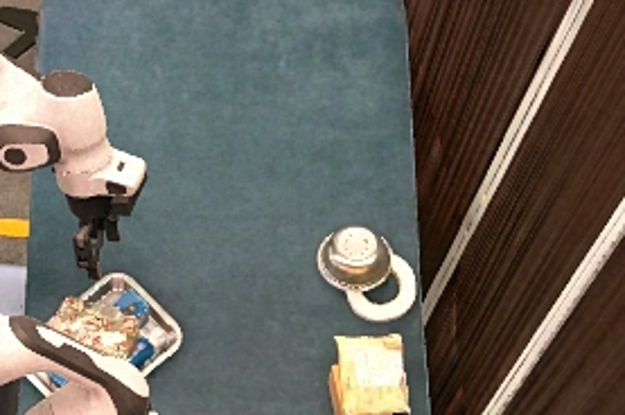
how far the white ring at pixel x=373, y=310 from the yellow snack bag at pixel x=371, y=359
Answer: 0.14 metres.
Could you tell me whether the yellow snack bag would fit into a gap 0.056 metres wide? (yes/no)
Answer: No.
